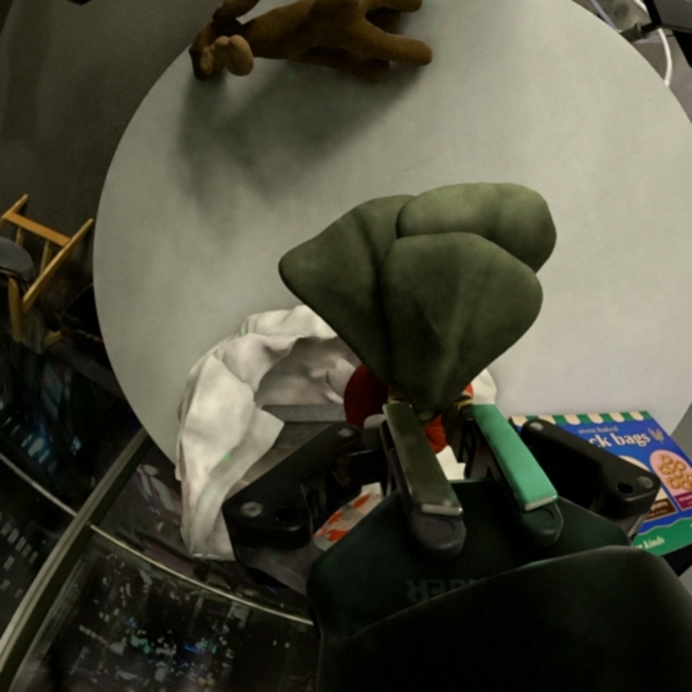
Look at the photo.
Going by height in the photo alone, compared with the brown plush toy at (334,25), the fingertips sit lower.
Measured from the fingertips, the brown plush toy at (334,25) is 0.249 meters away.
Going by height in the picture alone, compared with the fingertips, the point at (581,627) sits lower.
